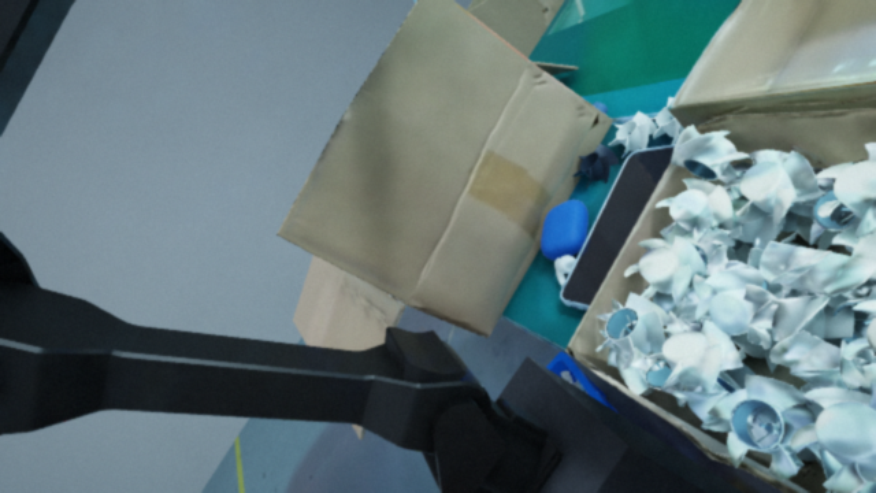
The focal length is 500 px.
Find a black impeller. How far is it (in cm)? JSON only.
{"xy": [597, 165], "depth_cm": 51.1}
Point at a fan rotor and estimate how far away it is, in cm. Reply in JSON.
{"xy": [691, 151], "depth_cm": 31.5}
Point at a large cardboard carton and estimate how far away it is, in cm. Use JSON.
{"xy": [423, 214], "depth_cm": 46.7}
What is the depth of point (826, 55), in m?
0.380
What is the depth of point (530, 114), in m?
0.502
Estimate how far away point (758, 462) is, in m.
0.272
